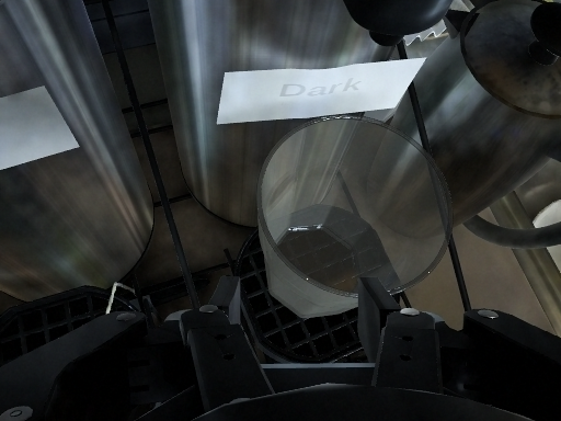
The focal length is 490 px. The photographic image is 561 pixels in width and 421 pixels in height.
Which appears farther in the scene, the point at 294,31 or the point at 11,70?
the point at 294,31

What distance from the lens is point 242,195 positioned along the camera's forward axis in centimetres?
37.1

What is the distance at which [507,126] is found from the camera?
0.29m

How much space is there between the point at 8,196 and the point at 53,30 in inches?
3.18

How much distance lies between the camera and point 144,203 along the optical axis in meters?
0.38

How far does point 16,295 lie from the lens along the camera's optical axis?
36.3 centimetres

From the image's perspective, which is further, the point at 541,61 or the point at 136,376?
the point at 541,61

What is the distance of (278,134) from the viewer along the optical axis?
28.4cm

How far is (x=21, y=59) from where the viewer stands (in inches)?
6.88

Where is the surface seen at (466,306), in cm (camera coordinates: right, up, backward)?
(12.4, -6.4, -32.5)

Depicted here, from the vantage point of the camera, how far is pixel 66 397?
3.79 inches

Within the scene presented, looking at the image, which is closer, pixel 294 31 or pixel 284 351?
pixel 294 31

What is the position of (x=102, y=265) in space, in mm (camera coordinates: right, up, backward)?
(-129, -40, -353)

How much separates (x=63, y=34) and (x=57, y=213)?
102 millimetres

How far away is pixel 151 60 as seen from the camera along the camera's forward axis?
0.52m

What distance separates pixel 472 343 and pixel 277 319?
203mm

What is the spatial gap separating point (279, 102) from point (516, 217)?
1.140ft
